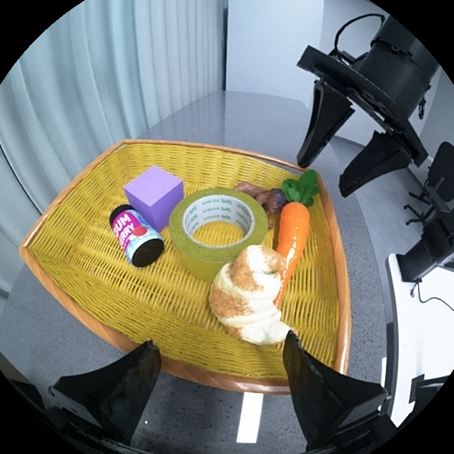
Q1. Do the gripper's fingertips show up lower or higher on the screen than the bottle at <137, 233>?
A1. lower

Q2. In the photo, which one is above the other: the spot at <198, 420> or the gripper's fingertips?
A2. the gripper's fingertips

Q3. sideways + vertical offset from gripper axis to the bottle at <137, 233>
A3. 9.0 centimetres left / 7.1 centimetres up

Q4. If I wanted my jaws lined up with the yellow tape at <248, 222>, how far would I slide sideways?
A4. 3.0 centimetres right

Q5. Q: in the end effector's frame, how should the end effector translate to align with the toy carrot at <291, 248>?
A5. 7.5 centimetres right / 5.4 centimetres up

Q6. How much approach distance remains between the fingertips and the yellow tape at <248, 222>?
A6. 12.4 centimetres

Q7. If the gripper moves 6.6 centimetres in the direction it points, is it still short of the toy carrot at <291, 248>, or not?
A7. yes

